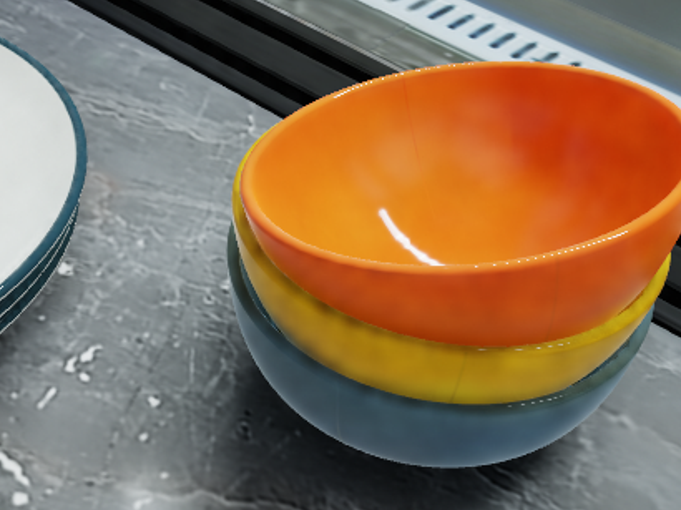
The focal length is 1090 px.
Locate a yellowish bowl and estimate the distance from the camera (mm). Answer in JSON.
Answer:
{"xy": [318, 323], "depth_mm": 247}

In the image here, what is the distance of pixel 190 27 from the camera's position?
1.516 ft

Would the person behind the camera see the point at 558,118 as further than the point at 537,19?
No

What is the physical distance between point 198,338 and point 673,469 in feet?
0.466

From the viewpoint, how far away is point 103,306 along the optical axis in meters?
0.333

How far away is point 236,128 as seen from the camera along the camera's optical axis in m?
0.412

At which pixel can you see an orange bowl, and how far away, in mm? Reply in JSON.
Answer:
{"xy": [371, 201], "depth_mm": 316}

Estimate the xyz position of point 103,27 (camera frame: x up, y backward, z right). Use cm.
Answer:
(9.5, -46.0, -9.9)

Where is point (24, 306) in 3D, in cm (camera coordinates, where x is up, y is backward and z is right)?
(-1.4, -29.4, -8.5)

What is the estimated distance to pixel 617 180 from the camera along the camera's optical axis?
0.971ft

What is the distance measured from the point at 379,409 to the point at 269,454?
5.2cm

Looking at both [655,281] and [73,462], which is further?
[73,462]

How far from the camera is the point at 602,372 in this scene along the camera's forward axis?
26.5cm

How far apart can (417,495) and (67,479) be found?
0.091 meters

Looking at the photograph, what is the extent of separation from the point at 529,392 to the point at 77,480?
0.119 m

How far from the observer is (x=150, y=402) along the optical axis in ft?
1.001

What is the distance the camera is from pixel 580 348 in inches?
9.60

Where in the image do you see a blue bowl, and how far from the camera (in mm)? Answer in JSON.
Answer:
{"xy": [455, 437], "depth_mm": 259}

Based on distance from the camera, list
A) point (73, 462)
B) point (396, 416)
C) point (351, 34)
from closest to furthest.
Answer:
1. point (396, 416)
2. point (73, 462)
3. point (351, 34)

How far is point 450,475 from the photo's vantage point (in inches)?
11.58
